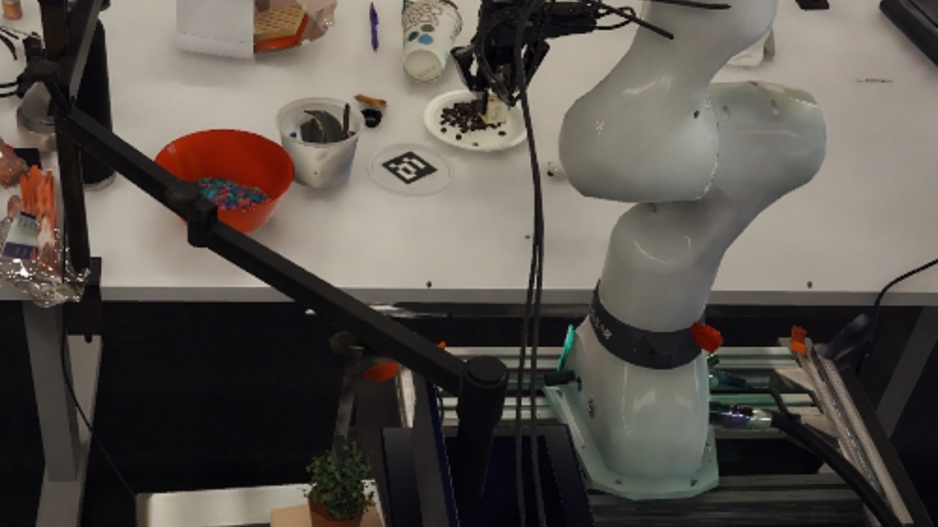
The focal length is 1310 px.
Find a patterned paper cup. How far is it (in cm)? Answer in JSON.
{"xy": [434, 32], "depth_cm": 190.4}
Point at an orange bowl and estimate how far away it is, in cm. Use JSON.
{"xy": [272, 165], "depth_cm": 167.5}
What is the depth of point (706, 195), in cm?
121.9
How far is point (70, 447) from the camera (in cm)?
222.6
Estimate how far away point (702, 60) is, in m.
1.139
